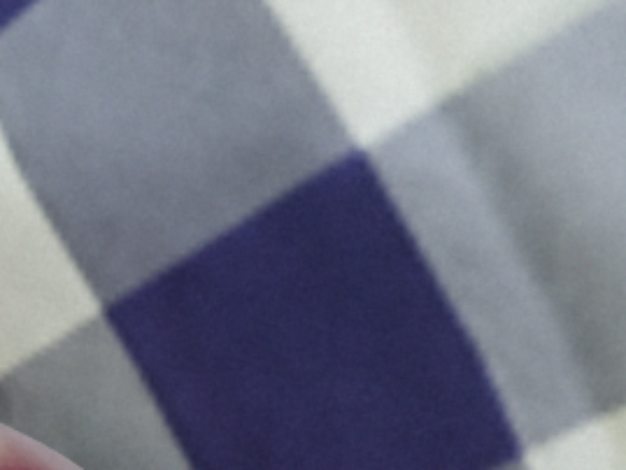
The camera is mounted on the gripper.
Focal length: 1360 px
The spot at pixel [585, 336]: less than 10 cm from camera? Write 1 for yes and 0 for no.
0
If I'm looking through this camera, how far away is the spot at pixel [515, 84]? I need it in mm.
154 mm
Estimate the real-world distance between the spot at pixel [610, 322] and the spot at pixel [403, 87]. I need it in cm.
3.6 cm
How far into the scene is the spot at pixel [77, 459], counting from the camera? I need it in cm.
18.6 cm
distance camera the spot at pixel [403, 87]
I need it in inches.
6.3 in
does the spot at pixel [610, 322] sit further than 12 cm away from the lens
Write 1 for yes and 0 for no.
1
